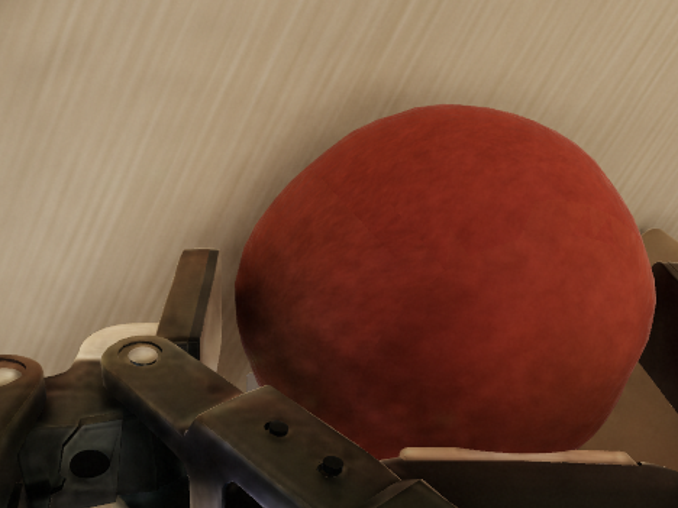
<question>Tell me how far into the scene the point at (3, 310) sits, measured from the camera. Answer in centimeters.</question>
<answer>16.6 centimeters.</answer>
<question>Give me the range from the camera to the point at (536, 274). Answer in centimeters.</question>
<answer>It's 12.4 centimeters away.</answer>
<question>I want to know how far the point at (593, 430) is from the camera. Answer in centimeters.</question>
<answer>14.0 centimeters, roughly.</answer>
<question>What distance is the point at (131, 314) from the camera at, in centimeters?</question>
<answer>17.7 centimeters.</answer>
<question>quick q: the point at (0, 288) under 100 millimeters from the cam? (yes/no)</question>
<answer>no</answer>
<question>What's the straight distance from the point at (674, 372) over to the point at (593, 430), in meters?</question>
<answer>It comes to 0.021 meters.</answer>
